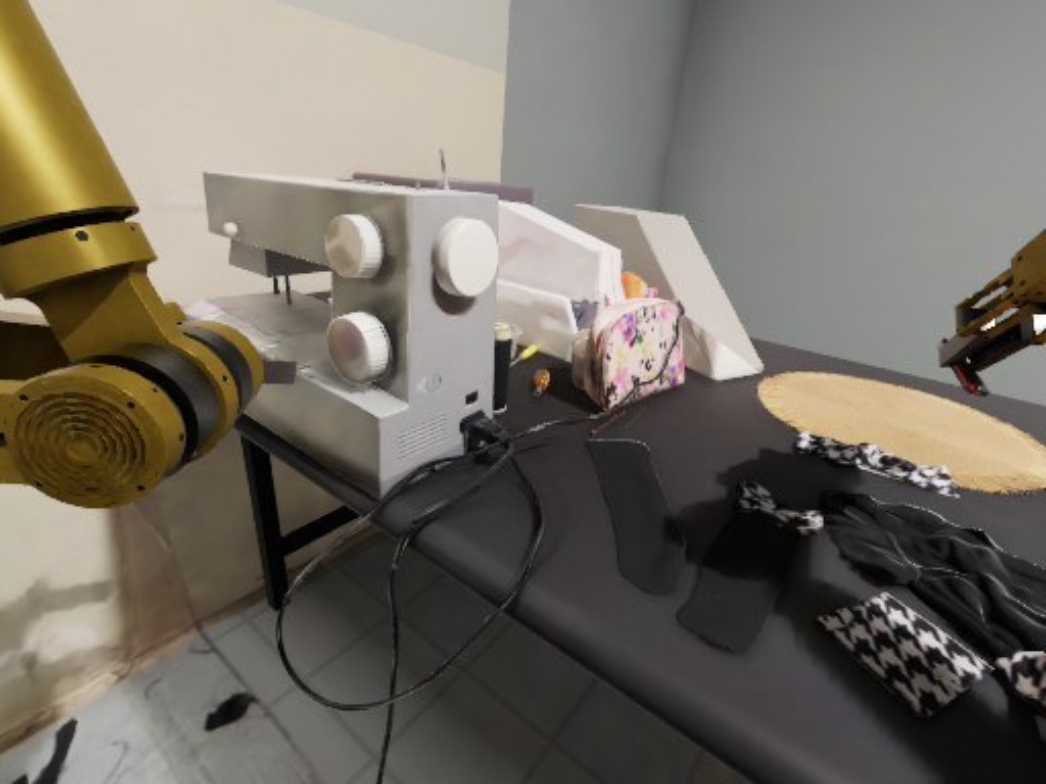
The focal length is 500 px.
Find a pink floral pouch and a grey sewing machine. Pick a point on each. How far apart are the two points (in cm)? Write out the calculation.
Pink floral pouch: at (650, 331), depth: about 71.9 cm
Grey sewing machine: at (423, 327), depth: about 46.6 cm
Offset across the image: about 27.7 cm
Depth offset = 71.9 - 46.6 = 25.3 cm
Straight-line distance = sqrt(offset across the image^2 + depth offset^2) = sqrt(27.7^2 + 25.3^2) = 37.5 cm
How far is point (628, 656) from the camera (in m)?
0.349
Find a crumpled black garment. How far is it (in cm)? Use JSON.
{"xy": [871, 540], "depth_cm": 47.5}
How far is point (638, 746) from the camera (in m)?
1.057
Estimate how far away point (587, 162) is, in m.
2.000
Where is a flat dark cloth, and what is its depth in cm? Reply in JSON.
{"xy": [660, 535], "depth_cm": 46.3}
